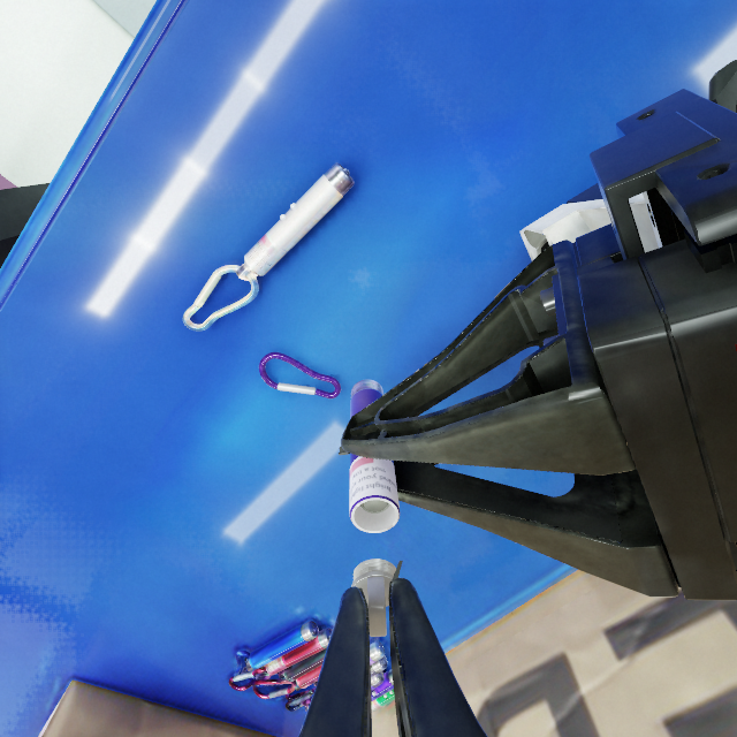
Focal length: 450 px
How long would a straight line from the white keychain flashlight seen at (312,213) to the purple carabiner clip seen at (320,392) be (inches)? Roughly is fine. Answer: 4
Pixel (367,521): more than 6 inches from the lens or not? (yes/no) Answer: No.
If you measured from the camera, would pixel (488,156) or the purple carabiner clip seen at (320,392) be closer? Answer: pixel (488,156)
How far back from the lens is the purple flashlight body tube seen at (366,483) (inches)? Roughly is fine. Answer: 5
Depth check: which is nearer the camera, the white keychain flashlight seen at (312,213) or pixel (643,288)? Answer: pixel (643,288)
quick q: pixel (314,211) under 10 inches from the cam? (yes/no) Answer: Yes.
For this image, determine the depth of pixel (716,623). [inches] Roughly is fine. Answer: 10
